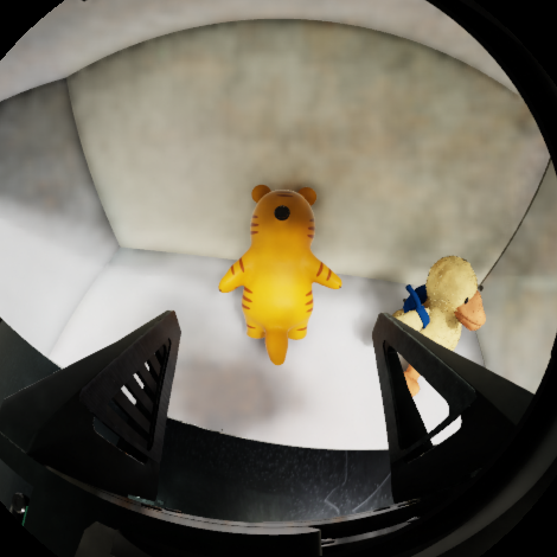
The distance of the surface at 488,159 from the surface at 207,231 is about 32.2 centimeters.
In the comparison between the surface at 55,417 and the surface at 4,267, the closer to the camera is the surface at 55,417.
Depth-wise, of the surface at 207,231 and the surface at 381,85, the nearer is the surface at 381,85.
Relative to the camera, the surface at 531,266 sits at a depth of 14.9 centimeters.
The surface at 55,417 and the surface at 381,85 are 24.6 centimeters apart.
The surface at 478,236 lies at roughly 21.3 centimeters from the camera.
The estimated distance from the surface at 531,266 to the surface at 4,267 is 53.0 centimeters.
